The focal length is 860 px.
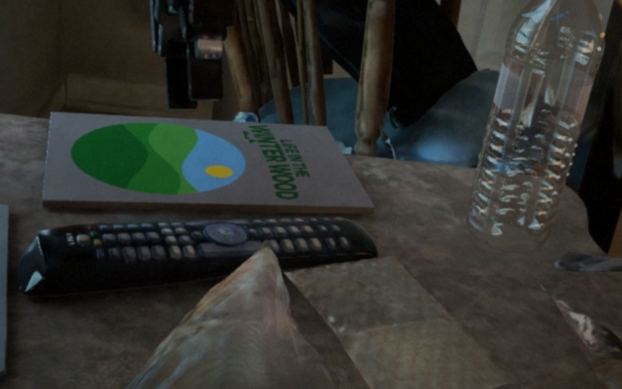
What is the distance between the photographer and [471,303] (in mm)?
540

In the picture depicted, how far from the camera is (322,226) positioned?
1.837ft

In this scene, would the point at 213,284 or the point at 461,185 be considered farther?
the point at 461,185

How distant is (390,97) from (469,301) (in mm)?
512

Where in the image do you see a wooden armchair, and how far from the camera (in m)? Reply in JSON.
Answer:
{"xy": [245, 58], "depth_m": 1.083}

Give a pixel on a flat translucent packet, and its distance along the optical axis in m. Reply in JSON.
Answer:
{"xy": [361, 304], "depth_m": 0.499}

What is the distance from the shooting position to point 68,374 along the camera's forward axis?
0.435m

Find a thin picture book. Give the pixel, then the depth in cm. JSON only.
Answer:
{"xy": [222, 159], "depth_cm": 66.8}

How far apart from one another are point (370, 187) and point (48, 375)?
0.313 m

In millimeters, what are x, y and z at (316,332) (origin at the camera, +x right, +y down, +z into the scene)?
(4, 79, 491)

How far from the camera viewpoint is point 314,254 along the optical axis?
538mm

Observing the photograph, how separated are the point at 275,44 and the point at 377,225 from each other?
47.1 cm

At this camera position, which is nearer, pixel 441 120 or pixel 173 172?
pixel 173 172

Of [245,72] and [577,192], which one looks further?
[245,72]

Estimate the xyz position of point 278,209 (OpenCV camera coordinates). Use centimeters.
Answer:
(-2.3, 1.1, 61.3)

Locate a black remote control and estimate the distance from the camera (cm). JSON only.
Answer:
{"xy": [56, 265], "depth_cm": 47.6}

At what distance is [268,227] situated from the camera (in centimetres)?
54.7

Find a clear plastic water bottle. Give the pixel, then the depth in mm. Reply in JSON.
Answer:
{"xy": [553, 54], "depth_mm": 533}

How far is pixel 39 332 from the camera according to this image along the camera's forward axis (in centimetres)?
46.1

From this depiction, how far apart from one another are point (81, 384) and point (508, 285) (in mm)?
280

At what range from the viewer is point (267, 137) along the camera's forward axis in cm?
71.8

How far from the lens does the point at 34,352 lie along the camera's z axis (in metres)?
0.446
